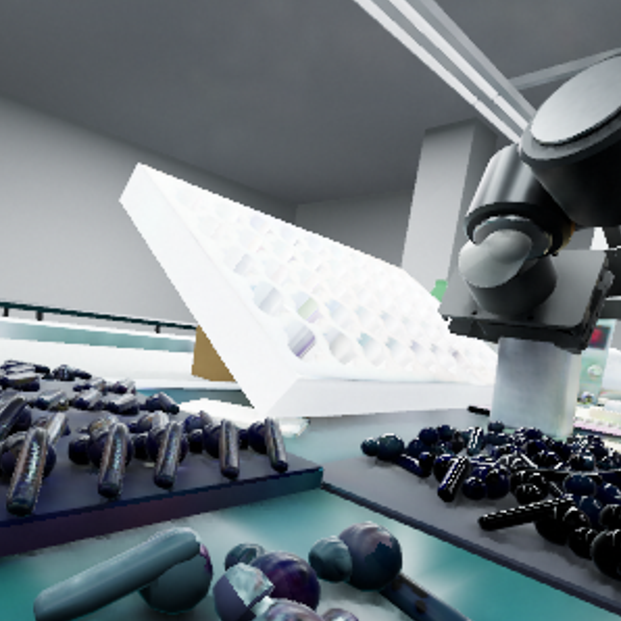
### Depth reading at pixel (x=371, y=451)? Round it.
24 centimetres

### For this image, determine the depth of pixel (x=522, y=586). Round it.
14 centimetres

### What's the camera's distance to the white tray at (x=355, y=351)? Round it.
39 centimetres

### distance from camera to pixel (x=582, y=569)? Round it.
16 centimetres

### Which is closer: pixel (x=588, y=584), pixel (x=536, y=457)?
pixel (x=588, y=584)

### Checking: how far is pixel (x=240, y=363) from my camera right now? Round it.
31 centimetres

### What is the depth value of pixel (x=380, y=555)? Round it.
11 centimetres

